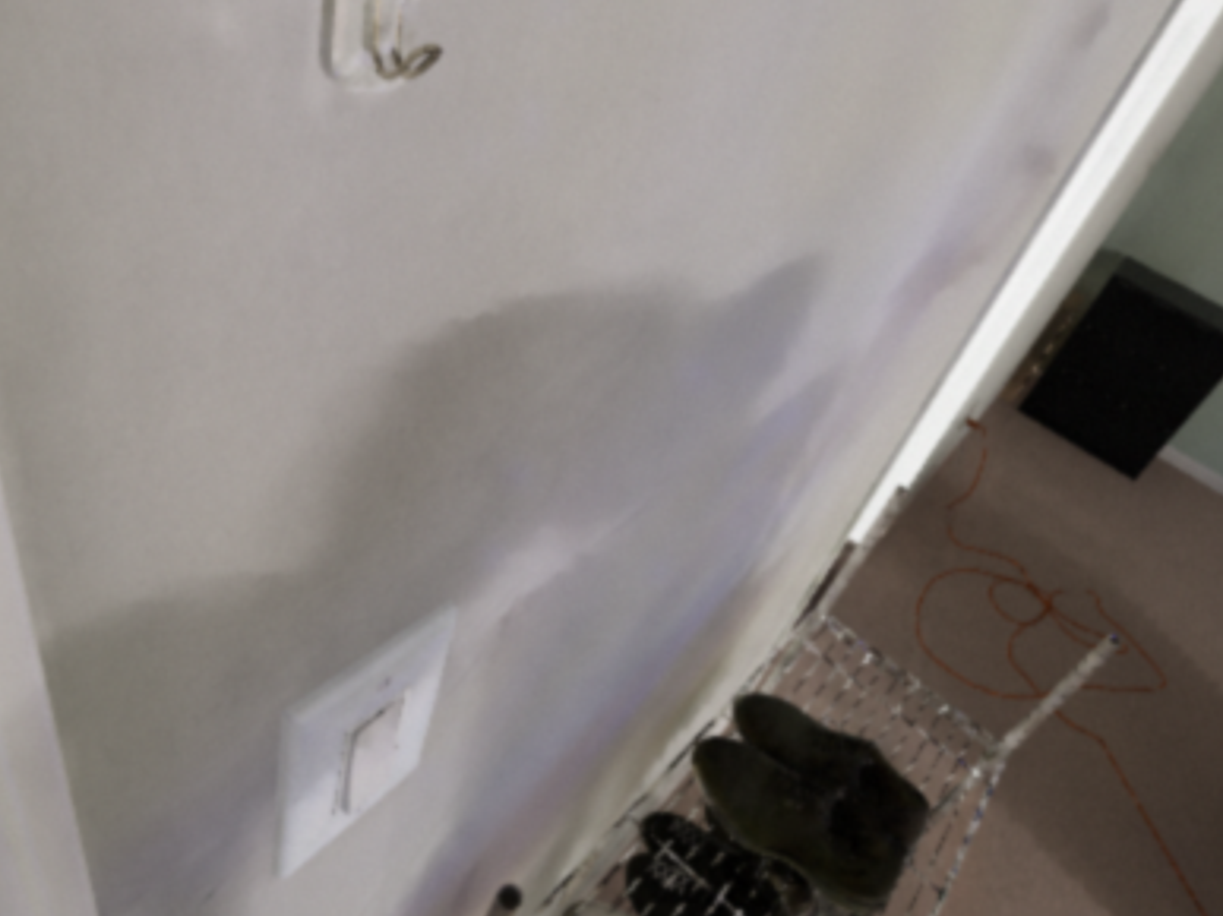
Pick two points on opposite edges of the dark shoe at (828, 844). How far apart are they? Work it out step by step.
Physical size: about 28.1 cm
Opposite edges: (699, 786), (900, 877)
Size in the image = sqrt((900 - 699)^2 + (877 - 786)^2) = 221 px
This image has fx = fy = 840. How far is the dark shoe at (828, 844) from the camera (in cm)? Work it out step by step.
Depth = focal length * physical size / size in the image = 840 * 28.1 / 221 = 106.8 cm
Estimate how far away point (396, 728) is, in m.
0.368
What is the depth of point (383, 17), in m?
0.161
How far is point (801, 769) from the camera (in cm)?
120.3
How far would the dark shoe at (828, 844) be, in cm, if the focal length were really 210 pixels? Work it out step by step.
Depth = focal length * physical size / size in the image = 210 * 28.1 / 221 = 26.7 cm
